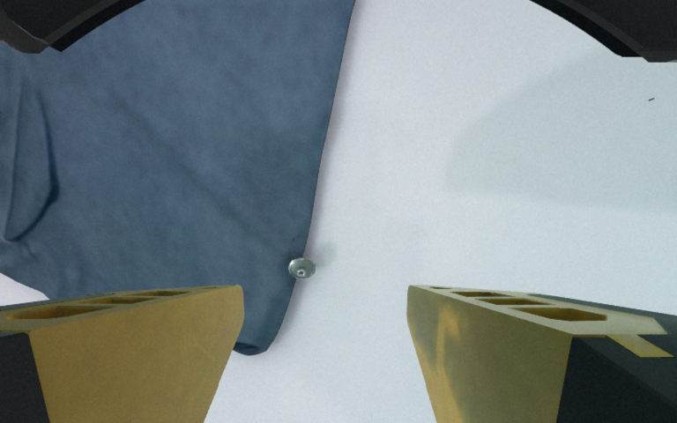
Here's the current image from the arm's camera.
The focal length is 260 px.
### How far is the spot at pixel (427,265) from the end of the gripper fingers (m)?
Roughly 0.104m.

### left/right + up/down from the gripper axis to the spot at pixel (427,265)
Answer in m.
Right 0.065m; down 0.020m.

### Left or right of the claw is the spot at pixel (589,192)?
Right.

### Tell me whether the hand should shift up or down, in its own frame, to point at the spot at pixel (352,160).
Up.

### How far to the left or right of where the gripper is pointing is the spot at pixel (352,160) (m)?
Right 0.015m.

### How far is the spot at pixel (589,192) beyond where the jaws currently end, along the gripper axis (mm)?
Roughly 65mm.

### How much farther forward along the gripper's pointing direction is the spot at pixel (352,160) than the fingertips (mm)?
Roughly 97mm.

